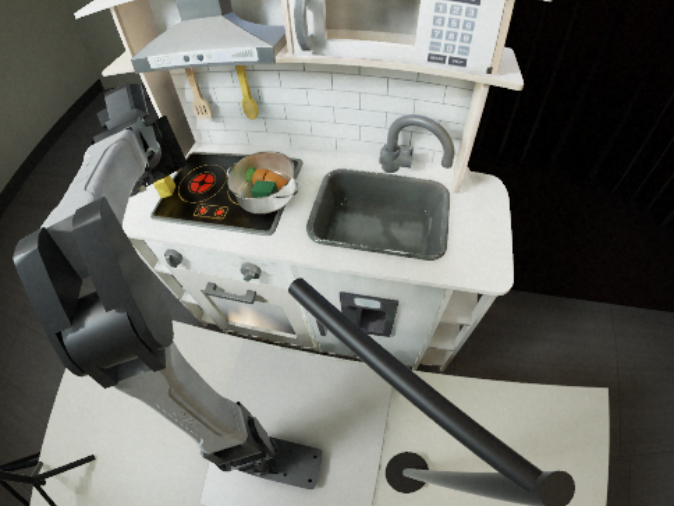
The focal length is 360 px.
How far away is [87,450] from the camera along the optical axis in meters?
0.530

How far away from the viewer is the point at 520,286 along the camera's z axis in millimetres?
1125

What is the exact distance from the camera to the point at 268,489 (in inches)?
19.44

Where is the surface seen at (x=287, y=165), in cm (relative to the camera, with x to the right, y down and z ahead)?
(-9.3, -16.2, 65.9)

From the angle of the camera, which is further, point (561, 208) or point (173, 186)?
point (561, 208)

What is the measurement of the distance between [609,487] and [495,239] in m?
0.930

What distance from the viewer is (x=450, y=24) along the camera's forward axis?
372mm

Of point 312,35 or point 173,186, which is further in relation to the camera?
point 173,186

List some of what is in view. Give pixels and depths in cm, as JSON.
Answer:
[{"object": "oven door", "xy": [279, 310], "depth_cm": 84.7}, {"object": "sink", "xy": [386, 213], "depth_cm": 70.6}, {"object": "silver metal pot", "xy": [236, 180], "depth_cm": 65.5}, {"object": "tap spout", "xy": [450, 155], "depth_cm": 57.7}, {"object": "microwave door", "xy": [412, 21], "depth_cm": 39.1}, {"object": "wooden slotted spatula", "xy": [202, 109], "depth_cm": 67.3}]

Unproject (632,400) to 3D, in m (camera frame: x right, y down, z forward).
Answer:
(0.975, 0.497, 0.851)

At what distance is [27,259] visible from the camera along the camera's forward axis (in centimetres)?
20.0

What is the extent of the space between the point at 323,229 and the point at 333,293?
120mm

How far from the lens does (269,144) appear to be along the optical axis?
2.469 ft

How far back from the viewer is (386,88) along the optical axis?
1.893 ft

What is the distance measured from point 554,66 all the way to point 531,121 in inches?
10.66

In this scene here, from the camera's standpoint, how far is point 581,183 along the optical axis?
4.510 ft

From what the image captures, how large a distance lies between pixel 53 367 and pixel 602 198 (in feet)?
7.921

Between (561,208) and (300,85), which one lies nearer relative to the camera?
(300,85)
